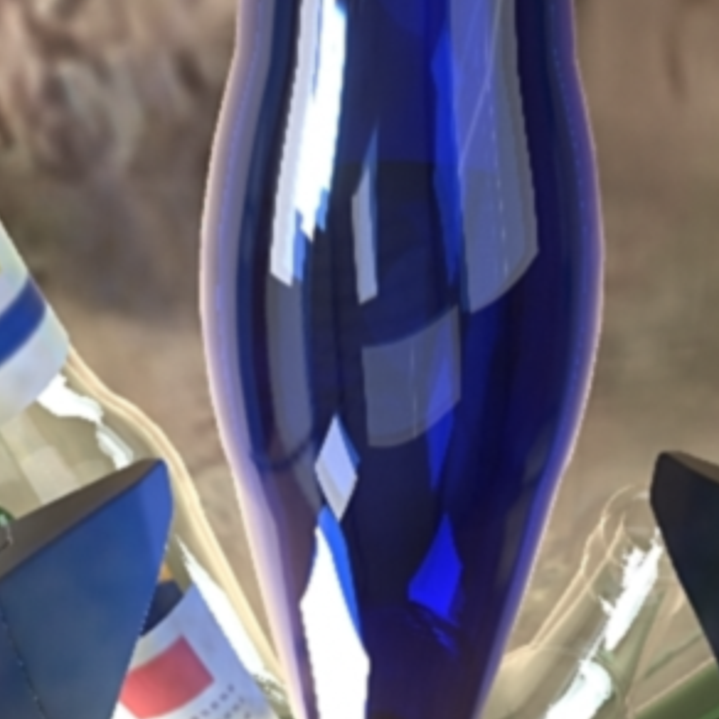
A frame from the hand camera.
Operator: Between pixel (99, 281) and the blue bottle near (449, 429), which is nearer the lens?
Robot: the blue bottle near (449, 429)
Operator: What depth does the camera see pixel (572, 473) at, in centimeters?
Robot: Around 16.6 centimeters.
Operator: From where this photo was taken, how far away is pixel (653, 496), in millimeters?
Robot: I'd estimate 107 millimeters.
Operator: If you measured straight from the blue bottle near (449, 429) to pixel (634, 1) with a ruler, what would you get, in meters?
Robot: About 0.083 meters.
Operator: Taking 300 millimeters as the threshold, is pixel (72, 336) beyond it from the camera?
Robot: No.
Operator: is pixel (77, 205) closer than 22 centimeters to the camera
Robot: Yes.
